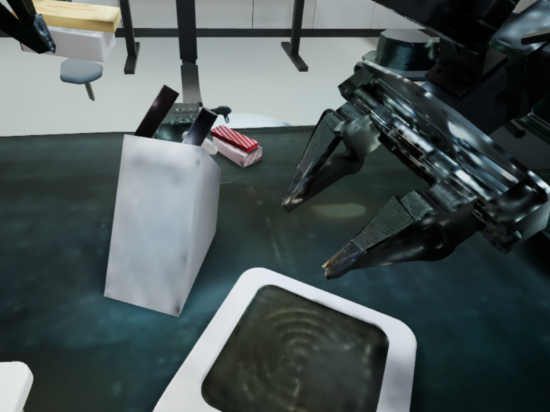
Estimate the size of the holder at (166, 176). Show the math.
Real span ≈ 15.3 cm
Edges: (153, 310), (174, 142)
Span in pixels = √((174 - 153)² + (310 - 142)²) = 169 px
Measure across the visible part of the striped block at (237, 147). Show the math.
Real span ≈ 8.3 cm
Edges: (210, 134), (260, 159)
Span in pixels = √((260 - 210)² + (159 - 134)²) = 56 px
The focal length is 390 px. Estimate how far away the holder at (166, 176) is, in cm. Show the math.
Depth = focal length × real span / span in pixels = 390 × 15.3 / 169 = 35.3 cm
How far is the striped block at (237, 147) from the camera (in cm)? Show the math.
Depth = focal length × real span / span in pixels = 390 × 8.3 / 56 = 57.8 cm
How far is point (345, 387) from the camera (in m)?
0.272
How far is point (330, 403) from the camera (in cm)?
26.3
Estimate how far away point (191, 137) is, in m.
0.335
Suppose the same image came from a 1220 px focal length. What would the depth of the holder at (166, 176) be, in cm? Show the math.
Depth = focal length × real span / span in pixels = 1220 × 15.3 / 169 = 110.4 cm
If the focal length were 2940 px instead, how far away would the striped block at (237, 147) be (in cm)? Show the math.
Depth = focal length × real span / span in pixels = 2940 × 8.3 / 56 = 435.8 cm
